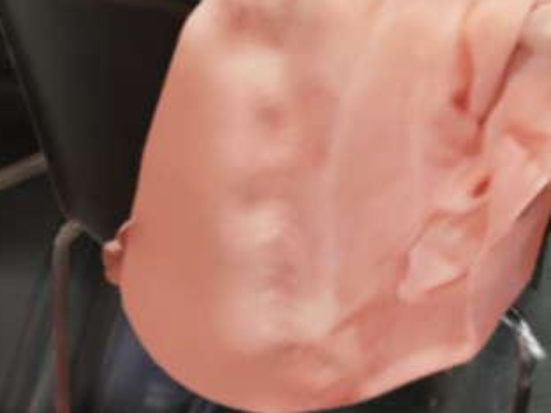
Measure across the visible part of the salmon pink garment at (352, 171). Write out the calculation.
Real span ≈ 27.2 cm
Endpoints: (162, 93), (538, 247)
Span in the image = √((538 - 162)² + (247 - 93)²) = 406 px
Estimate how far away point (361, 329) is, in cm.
70.1
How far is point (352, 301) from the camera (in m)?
0.686
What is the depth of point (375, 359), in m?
0.721
